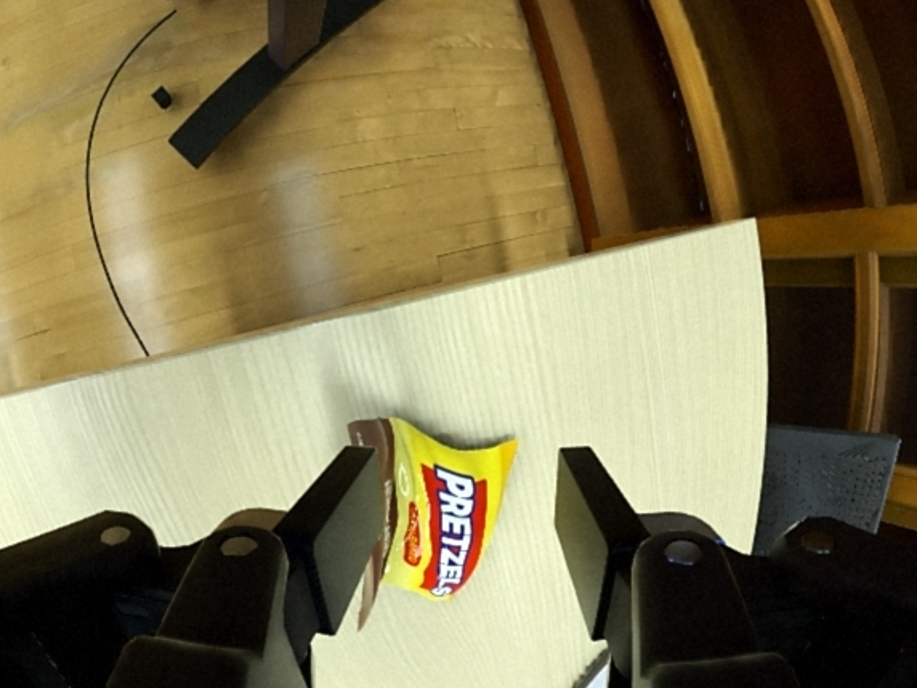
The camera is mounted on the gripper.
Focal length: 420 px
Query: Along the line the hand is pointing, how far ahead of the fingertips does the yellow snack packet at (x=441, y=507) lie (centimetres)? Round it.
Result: Estimated 10 centimetres.
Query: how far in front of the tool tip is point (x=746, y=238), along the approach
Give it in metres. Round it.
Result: Roughly 0.26 metres.
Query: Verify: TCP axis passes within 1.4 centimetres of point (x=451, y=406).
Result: No
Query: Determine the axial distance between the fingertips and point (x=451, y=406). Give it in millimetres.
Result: Estimated 135 millimetres.
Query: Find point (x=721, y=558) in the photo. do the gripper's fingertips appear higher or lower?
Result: In the photo, the gripper's fingertips appear higher than point (x=721, y=558).
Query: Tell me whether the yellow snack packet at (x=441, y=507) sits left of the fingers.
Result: Yes
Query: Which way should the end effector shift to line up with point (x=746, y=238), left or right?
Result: Right for point (x=746, y=238).
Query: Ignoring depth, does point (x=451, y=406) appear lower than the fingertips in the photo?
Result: No.
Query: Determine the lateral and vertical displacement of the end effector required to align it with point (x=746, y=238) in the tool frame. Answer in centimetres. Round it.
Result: Move the gripper 26 centimetres to the right and 8 centimetres up.
